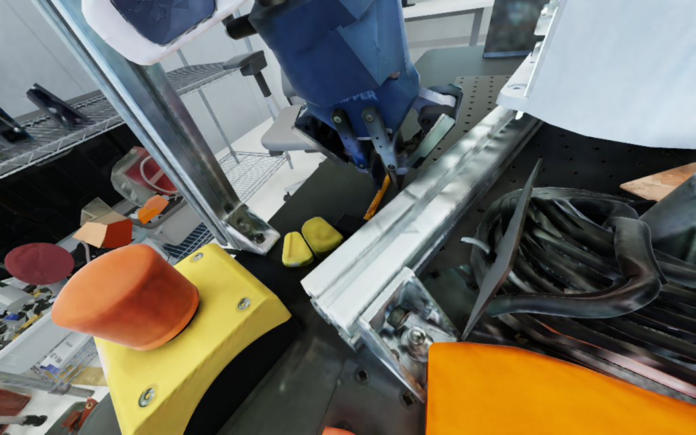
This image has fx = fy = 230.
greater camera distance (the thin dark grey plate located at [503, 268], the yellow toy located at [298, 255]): the yellow toy
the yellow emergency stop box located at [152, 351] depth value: 11.0 cm
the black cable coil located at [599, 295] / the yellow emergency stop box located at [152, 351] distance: 19.4 cm
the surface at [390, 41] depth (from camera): 11.5 cm
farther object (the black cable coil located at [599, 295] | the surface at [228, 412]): the surface at [228, 412]
